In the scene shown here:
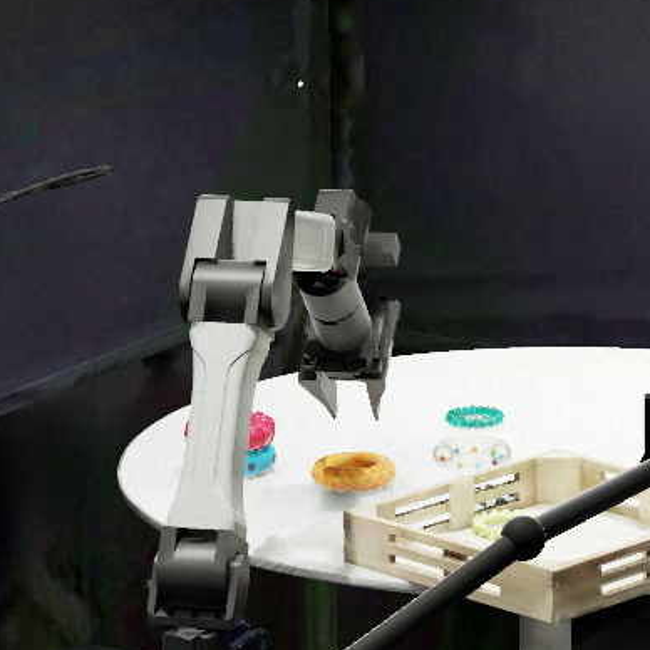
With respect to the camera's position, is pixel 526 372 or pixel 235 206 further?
pixel 526 372

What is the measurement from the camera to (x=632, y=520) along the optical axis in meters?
3.69

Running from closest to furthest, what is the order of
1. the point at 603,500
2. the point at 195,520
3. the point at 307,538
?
the point at 603,500
the point at 195,520
the point at 307,538

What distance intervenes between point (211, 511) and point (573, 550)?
0.43 metres

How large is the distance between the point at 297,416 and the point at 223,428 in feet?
2.45

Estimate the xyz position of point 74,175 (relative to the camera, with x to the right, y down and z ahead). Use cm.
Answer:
(-25.5, -15.3, 376.9)

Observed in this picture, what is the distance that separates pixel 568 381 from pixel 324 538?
25.46 inches

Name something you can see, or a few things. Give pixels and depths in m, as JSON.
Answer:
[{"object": "orange ring", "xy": [367, 476], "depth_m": 3.808}, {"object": "clear ring", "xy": [481, 451], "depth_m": 3.873}]

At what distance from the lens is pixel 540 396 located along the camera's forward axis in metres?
4.17

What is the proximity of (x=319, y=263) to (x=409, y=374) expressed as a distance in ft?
2.30

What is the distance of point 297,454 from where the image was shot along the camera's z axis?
396.2cm

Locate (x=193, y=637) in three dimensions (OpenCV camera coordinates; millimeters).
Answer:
(-119, 282, 3331)

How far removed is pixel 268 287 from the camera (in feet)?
11.11

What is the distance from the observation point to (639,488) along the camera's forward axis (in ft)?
10.45

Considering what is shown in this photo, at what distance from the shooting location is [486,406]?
408.6 cm

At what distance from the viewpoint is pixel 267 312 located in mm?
3391

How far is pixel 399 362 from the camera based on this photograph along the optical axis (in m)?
4.33

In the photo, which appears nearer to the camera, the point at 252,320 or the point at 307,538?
the point at 252,320
